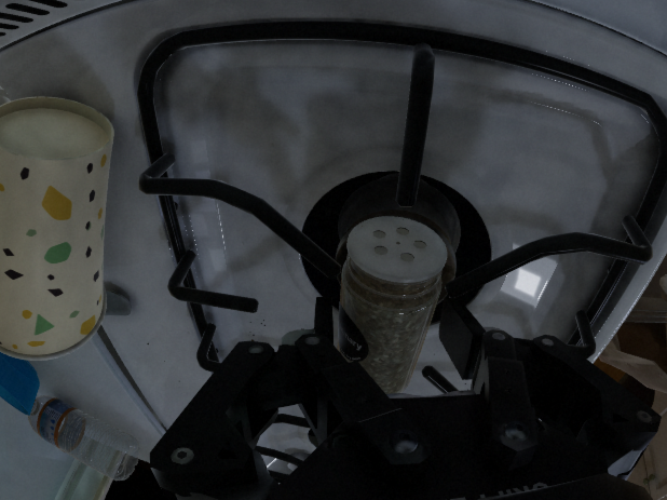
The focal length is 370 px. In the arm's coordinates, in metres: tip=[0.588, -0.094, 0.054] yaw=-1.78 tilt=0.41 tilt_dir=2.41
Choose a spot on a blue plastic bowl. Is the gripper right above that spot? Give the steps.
Blue plastic bowl: at (21, 384)
Spot straight below the gripper: (389, 289)
Error right in the image ~ -0.386 m
Error up in the image ~ -0.179 m
Image right, in the arm's axes = (cos(yaw), sin(yaw)) = (cos(-1.78), sin(-1.78)) = (-0.208, -0.978)
Image up, in the arm's axes = (-sin(yaw), cos(yaw)) = (0.978, -0.208)
Move = error right * image right + error up * image up = -0.386 * (-0.208, -0.978) + (-0.179) * (0.978, -0.208) = (-0.095, 0.415) m
New position = tip + move = (0.588, -0.094) + (-0.095, 0.415) = (0.493, 0.321) m
Length of the move = sqrt((-0.095)**2 + 0.415**2) = 0.426 m
Lined up (within 0.02 m)? 0.426 >= 0.02, so no
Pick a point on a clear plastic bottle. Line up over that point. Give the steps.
Clear plastic bottle: at (100, 445)
Spot straight below the gripper: (389, 289)
Error right in the image ~ -0.299 m
Error up in the image ~ -0.266 m
Image right, in the arm's axes = (cos(yaw), sin(yaw)) = (cos(-1.78), sin(-1.78)) = (-0.208, -0.978)
Image up, in the arm's axes = (-sin(yaw), cos(yaw)) = (0.978, -0.208)
Move = error right * image right + error up * image up = -0.299 * (-0.208, -0.978) + (-0.266) * (0.978, -0.208) = (-0.198, 0.348) m
New position = tip + move = (0.588, -0.094) + (-0.198, 0.348) = (0.390, 0.254) m
Length of the move = sqrt((-0.198)**2 + 0.348**2) = 0.400 m
Already lined up (within 0.02 m)? 0.400 >= 0.02, so no
